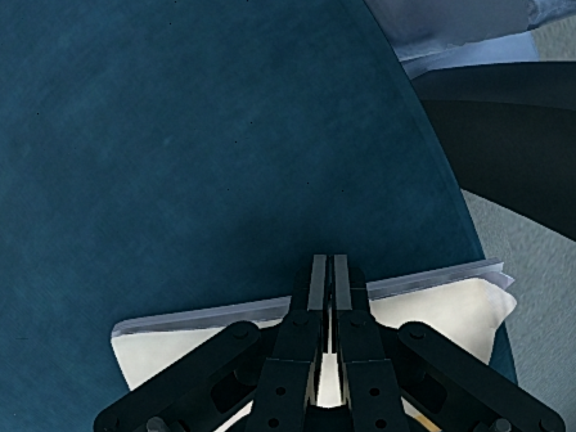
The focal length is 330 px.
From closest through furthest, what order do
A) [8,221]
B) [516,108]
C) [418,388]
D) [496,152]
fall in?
[418,388] < [8,221] < [516,108] < [496,152]

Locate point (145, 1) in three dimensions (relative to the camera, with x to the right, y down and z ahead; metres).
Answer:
(-0.057, -0.082, 0.103)

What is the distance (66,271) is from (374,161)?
0.482 feet

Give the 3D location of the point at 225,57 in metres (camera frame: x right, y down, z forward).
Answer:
(-0.025, -0.060, 0.115)

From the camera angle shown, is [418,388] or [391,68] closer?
[418,388]

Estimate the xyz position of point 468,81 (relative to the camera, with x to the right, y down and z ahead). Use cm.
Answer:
(22.4, -18.0, 36.0)

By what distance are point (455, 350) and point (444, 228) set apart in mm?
84

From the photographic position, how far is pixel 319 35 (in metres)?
0.117

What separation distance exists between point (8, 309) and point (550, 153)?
0.397 metres

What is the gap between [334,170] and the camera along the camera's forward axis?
0.135 meters

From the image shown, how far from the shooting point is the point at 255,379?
98 mm

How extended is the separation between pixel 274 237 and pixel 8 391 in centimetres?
20.6

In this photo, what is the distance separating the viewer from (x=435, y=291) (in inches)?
5.74

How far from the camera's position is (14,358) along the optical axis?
0.446 ft

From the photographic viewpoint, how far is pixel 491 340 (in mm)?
167

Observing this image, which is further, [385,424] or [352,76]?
[352,76]

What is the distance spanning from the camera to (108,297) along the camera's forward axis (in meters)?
0.136

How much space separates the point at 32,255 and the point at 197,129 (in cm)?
9.8

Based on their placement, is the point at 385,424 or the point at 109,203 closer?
the point at 385,424

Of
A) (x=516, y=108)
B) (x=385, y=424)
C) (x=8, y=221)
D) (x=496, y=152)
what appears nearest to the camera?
(x=385, y=424)

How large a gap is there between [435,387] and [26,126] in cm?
18.6

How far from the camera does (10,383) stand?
14.0 centimetres

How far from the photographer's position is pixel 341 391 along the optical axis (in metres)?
0.094
